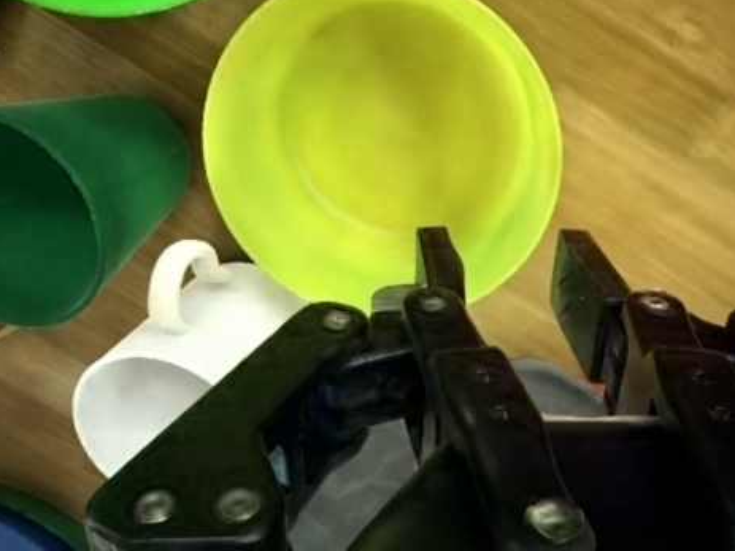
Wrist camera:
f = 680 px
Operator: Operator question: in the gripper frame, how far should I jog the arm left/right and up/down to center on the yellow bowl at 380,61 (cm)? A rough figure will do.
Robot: Left 3 cm and up 3 cm.
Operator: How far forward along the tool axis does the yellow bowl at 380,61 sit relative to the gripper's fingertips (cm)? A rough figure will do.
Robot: 11 cm.
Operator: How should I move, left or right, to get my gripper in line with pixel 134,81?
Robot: Left.
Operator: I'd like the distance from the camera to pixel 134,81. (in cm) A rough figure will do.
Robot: 28 cm.
